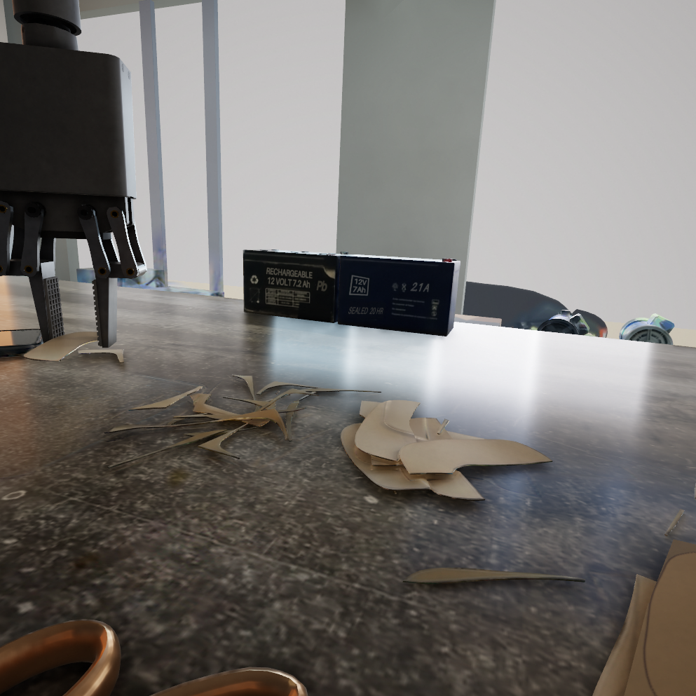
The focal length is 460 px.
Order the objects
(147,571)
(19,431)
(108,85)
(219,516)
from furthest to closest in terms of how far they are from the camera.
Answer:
(108,85)
(19,431)
(219,516)
(147,571)

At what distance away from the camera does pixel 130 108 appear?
14.00 inches

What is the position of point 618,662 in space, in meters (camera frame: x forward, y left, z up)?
(0.140, -0.083, -0.096)

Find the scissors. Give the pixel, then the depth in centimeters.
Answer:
(89, 639), 12.9 centimeters

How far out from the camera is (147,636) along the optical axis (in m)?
0.144

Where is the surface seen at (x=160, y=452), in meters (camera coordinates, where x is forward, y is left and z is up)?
(0.262, 0.106, -0.059)

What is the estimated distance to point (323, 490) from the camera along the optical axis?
23.0 cm

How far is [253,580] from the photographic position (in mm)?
169

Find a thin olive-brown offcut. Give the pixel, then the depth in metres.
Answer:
[448, 574], 0.174 metres

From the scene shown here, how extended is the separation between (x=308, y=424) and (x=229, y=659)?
0.178 metres

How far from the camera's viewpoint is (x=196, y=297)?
33.67 inches

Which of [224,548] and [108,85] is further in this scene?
[108,85]

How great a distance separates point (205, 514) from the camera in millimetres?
207

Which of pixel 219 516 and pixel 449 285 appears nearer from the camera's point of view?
pixel 219 516

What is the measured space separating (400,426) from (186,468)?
5.03 inches

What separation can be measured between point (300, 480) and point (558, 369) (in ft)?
1.122

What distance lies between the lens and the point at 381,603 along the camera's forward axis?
0.161m

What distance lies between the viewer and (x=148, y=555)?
0.179m

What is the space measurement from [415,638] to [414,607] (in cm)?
1.3
